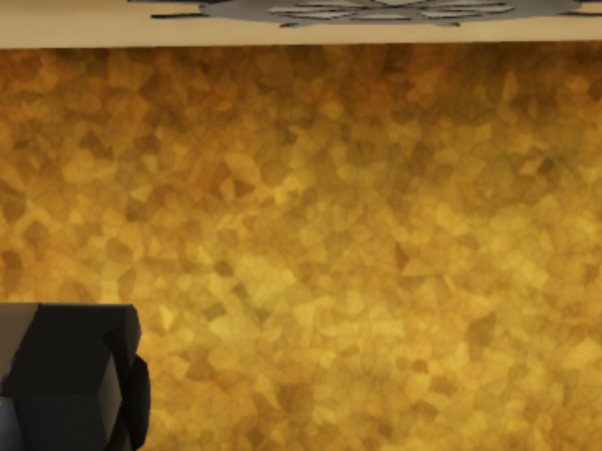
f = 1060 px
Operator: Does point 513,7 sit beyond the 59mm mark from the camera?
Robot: yes
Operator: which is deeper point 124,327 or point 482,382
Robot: point 482,382
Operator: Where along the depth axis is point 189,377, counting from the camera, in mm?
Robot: 255
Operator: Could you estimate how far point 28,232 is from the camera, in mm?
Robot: 255
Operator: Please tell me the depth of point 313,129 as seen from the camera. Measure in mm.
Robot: 245
